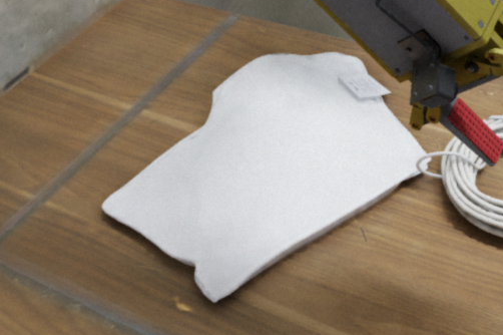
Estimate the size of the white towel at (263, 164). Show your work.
Physical size ≈ 32.2 cm
Edge pixels: (150, 240), (382, 86)
Size in pixels = √((382 − 150)² + (240 − 86)²) = 278 px
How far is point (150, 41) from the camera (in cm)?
123.5
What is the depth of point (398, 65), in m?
0.642
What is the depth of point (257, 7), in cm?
158.7
